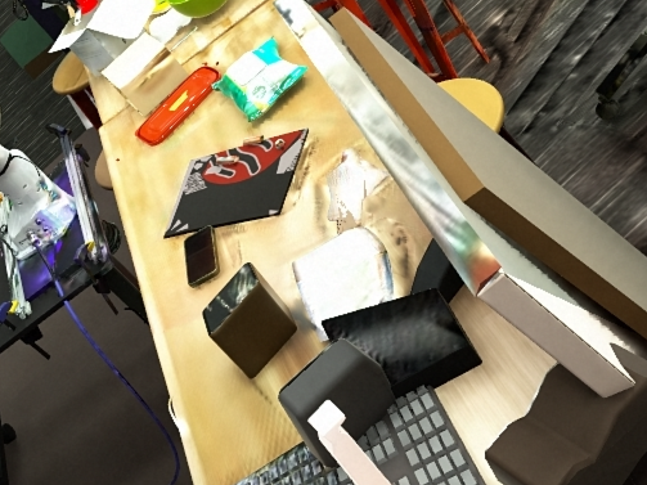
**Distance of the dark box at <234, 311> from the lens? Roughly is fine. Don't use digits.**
One hundred fifty-five centimetres.

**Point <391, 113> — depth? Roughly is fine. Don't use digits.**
One hundred twenty-nine centimetres.

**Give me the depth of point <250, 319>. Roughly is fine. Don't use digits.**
One hundred fifty-seven centimetres.

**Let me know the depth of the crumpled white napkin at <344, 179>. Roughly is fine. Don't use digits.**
One hundred eighty-three centimetres.

